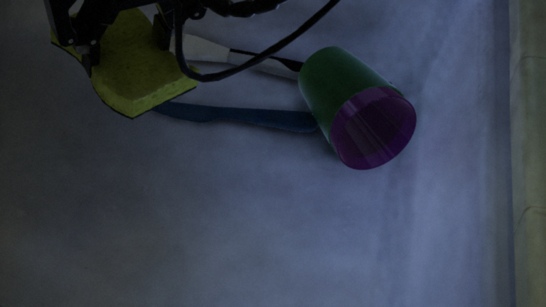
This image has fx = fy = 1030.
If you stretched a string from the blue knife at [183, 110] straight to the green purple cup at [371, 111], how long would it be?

~0.170 m

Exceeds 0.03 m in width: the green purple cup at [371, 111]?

Yes.

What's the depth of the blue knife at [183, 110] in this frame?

It's 0.920 m away.

